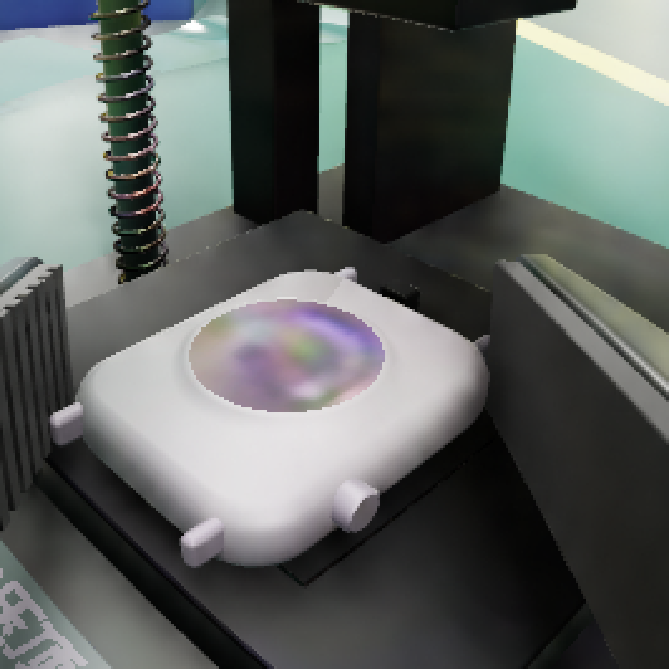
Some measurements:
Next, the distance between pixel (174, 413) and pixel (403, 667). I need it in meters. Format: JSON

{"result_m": 0.038}

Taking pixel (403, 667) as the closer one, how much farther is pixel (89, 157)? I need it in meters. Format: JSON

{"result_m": 0.202}

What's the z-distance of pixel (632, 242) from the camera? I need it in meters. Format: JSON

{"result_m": 0.193}

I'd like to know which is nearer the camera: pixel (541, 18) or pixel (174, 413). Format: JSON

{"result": "pixel (174, 413)"}

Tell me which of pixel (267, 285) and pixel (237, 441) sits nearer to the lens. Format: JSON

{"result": "pixel (237, 441)"}

